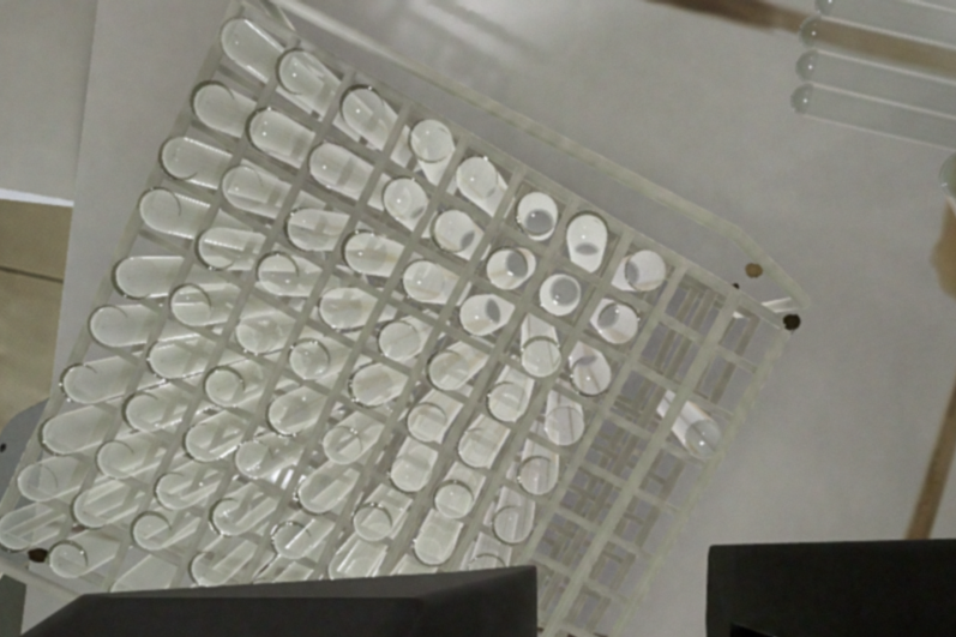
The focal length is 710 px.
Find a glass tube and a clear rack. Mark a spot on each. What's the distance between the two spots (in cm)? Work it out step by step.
Glass tube: at (906, 89), depth ≈ 25.2 cm
Clear rack: at (245, 505), depth ≈ 20.4 cm
Difference in the image plane ≈ 25.4 cm
Depth difference = 25.2 - 20.4 = 4.8 cm
Straight-line distance = √(difference in the image plane² + depth difference²) = √(25.4² + 4.8²) = 25.8 cm
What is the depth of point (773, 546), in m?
0.08
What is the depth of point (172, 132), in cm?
19.5
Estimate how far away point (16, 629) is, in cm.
35.5
